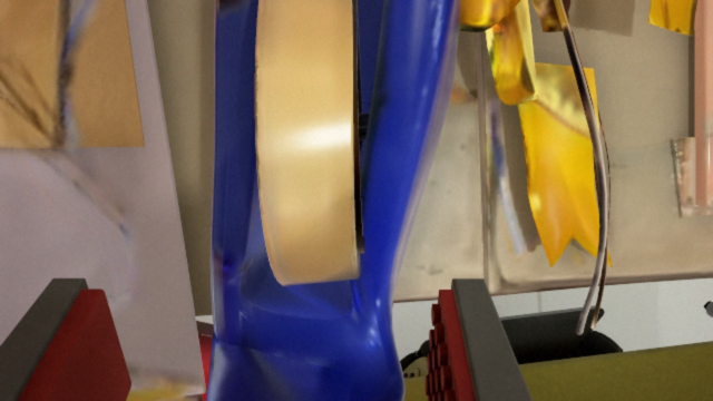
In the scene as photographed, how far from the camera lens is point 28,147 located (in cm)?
24.7

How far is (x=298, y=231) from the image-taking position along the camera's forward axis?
147 millimetres

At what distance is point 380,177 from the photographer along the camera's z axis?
17.8 cm

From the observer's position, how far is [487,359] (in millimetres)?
76

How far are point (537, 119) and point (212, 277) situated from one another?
137 mm

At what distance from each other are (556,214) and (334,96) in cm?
13.9

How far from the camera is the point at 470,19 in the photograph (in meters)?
0.218

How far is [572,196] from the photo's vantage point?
9.61 inches

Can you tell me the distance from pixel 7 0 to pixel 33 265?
108 mm

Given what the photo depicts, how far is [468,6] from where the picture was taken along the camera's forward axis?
217mm

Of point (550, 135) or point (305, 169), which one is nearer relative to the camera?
point (305, 169)

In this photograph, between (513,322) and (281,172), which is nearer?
(281,172)

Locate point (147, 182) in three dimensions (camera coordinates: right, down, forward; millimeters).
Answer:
(-87, -8, 251)

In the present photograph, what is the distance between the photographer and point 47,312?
0.083 metres

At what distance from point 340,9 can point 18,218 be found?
184 millimetres

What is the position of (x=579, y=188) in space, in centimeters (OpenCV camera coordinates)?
(9.0, -0.5, 24.4)

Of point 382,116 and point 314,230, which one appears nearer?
point 314,230
